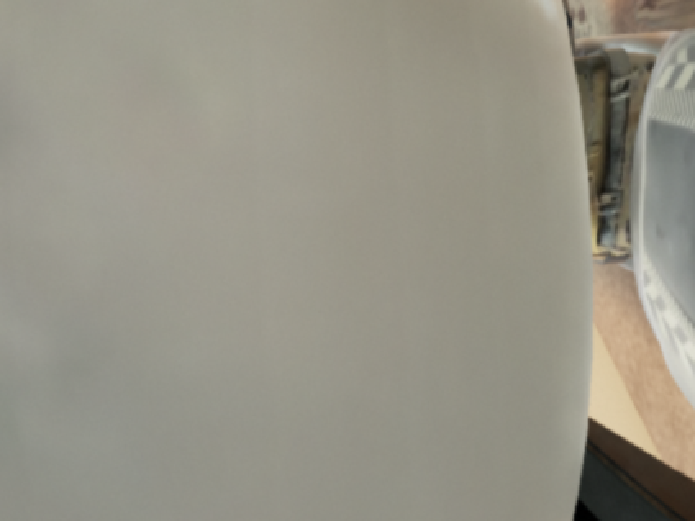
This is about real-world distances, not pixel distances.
Going straight from point (x=453, y=449) to point (x=494, y=369) covers six millimetres.
Of point (x=659, y=297) and point (x=379, y=41), the one sitting further away is point (x=659, y=297).
In this image, the depth of point (x=494, y=369) is roughly thirty-eight millimetres.
The picture puts point (x=484, y=35) at a depth of forty millimetres.
Seen from the camera, point (x=453, y=449) lies at a depth of thirty-seven millimetres.
Between point (x=672, y=110) and point (x=120, y=69), the object deeper in the scene is point (x=672, y=110).
